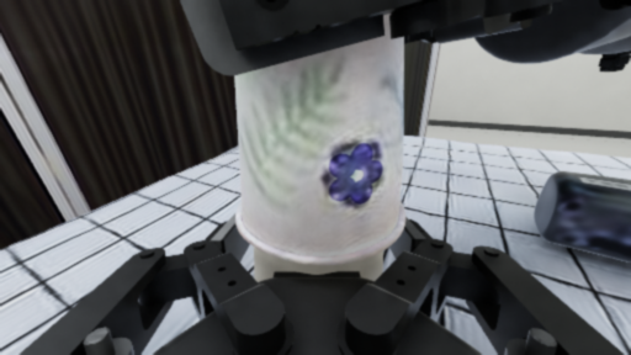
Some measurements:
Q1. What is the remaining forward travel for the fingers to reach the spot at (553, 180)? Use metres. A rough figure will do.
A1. 0.02 m

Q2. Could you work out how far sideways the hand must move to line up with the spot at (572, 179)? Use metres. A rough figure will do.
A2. 0.17 m to the right

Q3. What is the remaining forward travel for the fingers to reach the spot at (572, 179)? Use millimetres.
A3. 11 mm

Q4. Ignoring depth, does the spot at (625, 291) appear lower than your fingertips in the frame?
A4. yes

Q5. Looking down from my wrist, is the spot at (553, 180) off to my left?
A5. no

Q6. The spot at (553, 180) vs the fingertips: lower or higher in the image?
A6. higher

